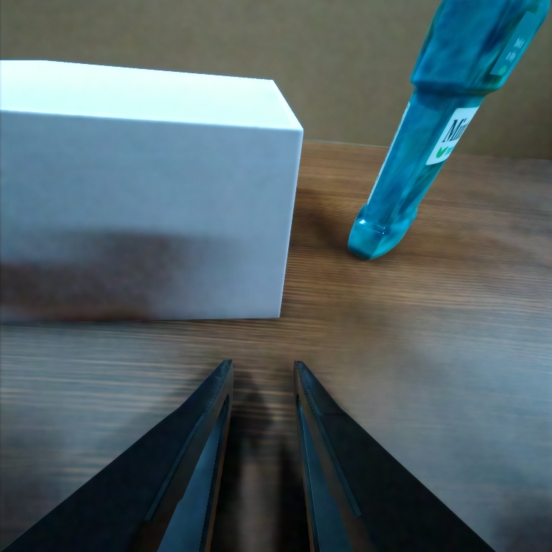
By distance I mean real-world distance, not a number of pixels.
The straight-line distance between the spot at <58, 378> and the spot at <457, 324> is 0.214 m.
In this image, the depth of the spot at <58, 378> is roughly 0.091 m.
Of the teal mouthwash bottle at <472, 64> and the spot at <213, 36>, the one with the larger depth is the spot at <213, 36>.
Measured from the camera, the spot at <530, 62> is 0.310 m away.
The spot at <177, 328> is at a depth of 0.110 m.
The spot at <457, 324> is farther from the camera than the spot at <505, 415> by 0.032 m.
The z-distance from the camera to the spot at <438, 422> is 0.088 m.
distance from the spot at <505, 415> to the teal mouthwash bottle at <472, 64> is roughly 0.149 m
